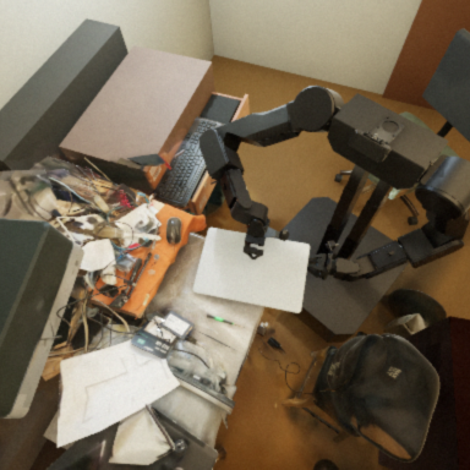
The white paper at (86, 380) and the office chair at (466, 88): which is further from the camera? The office chair, it's more distant.
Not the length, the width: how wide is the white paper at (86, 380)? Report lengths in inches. It measures about 8.1 inches.
